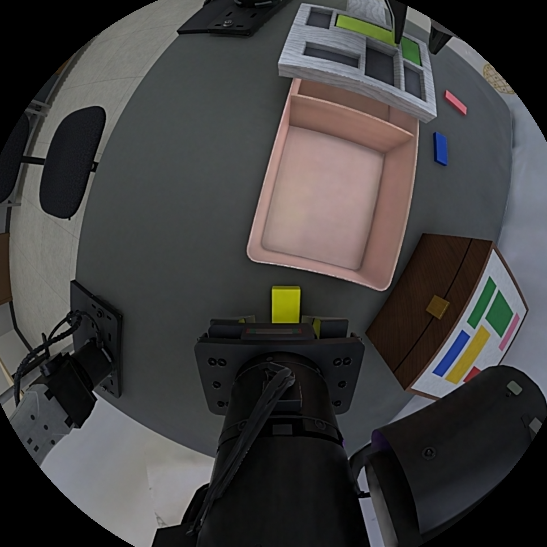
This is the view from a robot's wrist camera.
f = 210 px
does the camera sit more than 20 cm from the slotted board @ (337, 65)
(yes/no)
no
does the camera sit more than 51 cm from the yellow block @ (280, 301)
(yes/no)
no
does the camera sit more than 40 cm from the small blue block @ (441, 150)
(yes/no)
no
